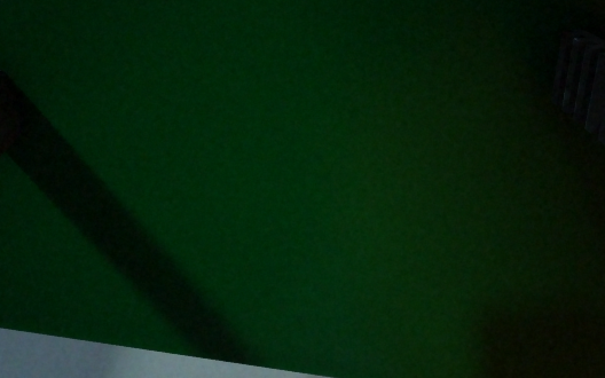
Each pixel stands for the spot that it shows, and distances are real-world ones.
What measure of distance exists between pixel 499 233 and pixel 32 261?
0.097m

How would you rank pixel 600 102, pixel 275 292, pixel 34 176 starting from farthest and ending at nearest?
pixel 275 292
pixel 34 176
pixel 600 102

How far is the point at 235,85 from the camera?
97 mm

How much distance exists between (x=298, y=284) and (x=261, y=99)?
46mm

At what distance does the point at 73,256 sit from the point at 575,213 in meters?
0.103

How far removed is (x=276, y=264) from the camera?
122 millimetres

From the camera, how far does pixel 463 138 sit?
0.348 feet

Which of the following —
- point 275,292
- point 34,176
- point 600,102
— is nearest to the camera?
point 600,102

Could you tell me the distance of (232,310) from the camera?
13.0 cm

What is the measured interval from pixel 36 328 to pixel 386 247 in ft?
0.263

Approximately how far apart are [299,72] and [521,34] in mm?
37

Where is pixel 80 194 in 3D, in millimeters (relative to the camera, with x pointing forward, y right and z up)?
(109, -42, -1)

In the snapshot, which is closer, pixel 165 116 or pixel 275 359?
pixel 165 116

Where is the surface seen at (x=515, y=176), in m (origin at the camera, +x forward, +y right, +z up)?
(0.112, 0.041, 0.002)

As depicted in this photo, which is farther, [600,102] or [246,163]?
[246,163]

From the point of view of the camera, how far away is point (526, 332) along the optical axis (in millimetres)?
140

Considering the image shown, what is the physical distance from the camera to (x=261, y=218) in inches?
4.51

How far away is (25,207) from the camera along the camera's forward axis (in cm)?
11.0

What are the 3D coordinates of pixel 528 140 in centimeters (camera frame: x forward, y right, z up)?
(10.7, 4.2, 0.9)

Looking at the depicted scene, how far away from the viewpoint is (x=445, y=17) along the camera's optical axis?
0.092 m

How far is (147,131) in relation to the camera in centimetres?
10.1

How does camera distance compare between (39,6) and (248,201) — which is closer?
(39,6)

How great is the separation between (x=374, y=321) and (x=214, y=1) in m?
0.082
